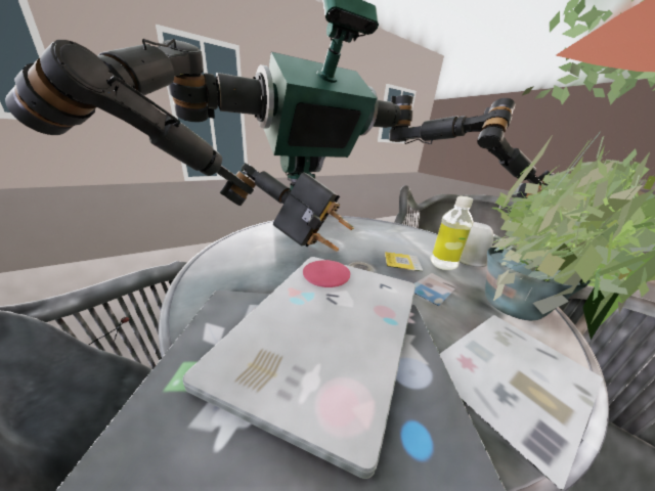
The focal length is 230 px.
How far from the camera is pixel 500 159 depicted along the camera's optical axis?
2.634 ft

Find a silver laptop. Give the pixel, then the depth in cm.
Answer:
[266, 369], 25.5 cm

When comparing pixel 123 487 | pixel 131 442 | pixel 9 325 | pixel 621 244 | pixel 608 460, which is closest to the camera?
pixel 123 487

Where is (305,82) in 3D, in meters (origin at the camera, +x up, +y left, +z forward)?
(0.469, 0.068, 0.666)

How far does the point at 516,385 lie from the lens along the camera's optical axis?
0.314 m

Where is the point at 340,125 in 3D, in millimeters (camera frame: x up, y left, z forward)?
(418, -39, 807)

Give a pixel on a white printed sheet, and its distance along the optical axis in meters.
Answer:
(524, 372), 0.332 meters

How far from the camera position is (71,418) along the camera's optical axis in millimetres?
266

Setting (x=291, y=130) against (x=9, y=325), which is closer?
(x=9, y=325)

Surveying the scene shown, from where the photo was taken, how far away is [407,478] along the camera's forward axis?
198mm

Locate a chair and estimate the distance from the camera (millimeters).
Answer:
(121, 288), 452 millimeters

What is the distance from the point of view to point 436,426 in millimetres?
237

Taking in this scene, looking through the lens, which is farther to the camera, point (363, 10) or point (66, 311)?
point (363, 10)

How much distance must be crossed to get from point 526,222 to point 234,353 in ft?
1.623

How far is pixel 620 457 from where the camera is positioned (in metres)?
0.497

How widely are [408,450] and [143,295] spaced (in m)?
0.560

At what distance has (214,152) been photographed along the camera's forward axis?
48.9cm

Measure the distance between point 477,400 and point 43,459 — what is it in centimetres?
47.2

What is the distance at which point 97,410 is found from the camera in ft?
0.924

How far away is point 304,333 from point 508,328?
0.359 metres

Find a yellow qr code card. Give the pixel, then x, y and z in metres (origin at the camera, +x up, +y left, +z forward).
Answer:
[401, 263], at (-0.045, -0.184, 0.594)

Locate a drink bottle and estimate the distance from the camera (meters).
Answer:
(452, 229), 0.534 meters

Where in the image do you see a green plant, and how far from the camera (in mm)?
(535,252), 376 mm
